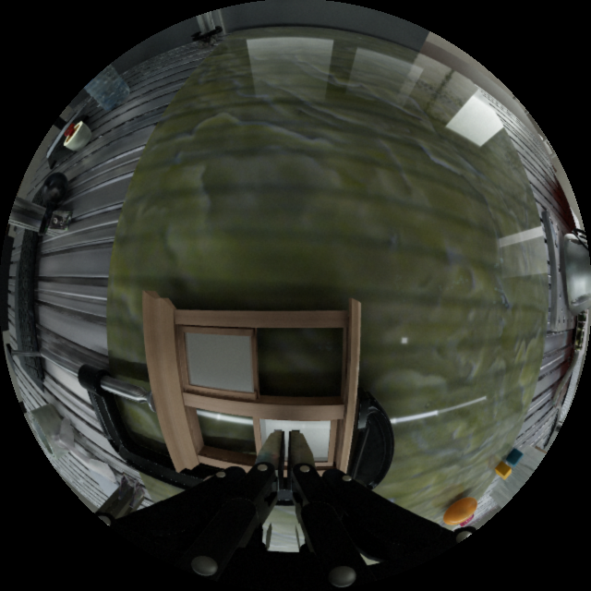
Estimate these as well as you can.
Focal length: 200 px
> Depth to the spot at pixel (199,389), please.
a) 12.6 cm
b) 21.5 cm
a)
> If I drew a straight line from the spot at pixel (162,252) to the spot at pixel (367,428), how long would it be?
a) 20.5 cm
b) 12.7 cm
c) 33.1 cm
a)
> What's the camera depth reading for the wooden sliding window @ (223,379)?
a) 8.7 cm
b) 12.7 cm
b)
> Which sits in front relative to the camera, the spot at pixel (291,79) or the spot at pixel (367,428)?
a) the spot at pixel (291,79)
b) the spot at pixel (367,428)
b)
